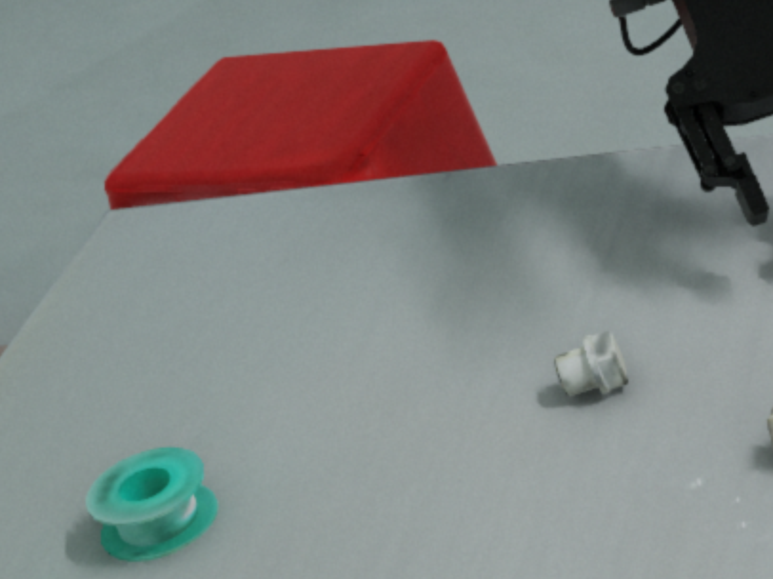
### How wide does the hand have to open to take the green tape spool?
~4.9 centimetres

